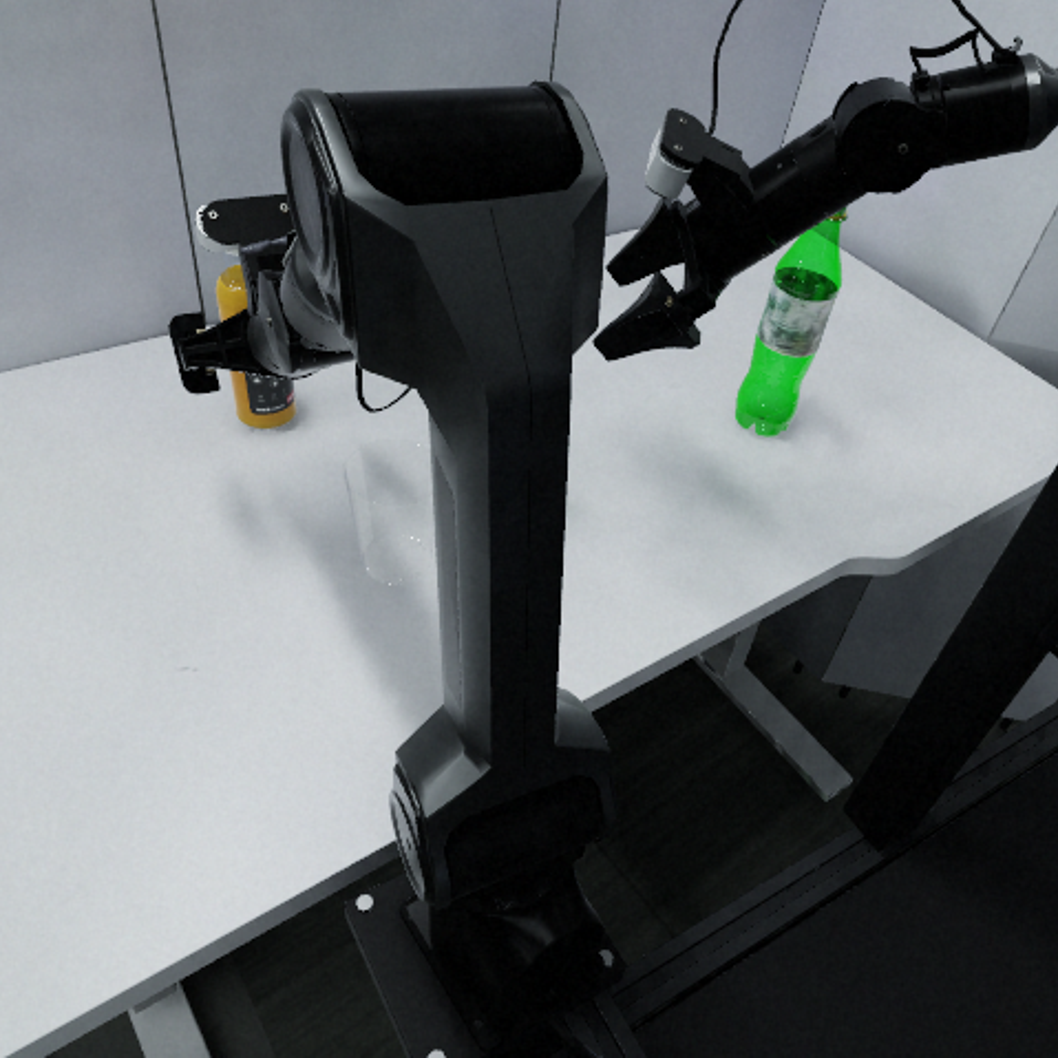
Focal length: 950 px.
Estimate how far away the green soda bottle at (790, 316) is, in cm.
89.1
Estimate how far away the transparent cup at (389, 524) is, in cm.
74.8
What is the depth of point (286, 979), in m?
1.228
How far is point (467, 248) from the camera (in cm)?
29.3
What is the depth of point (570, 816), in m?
0.439
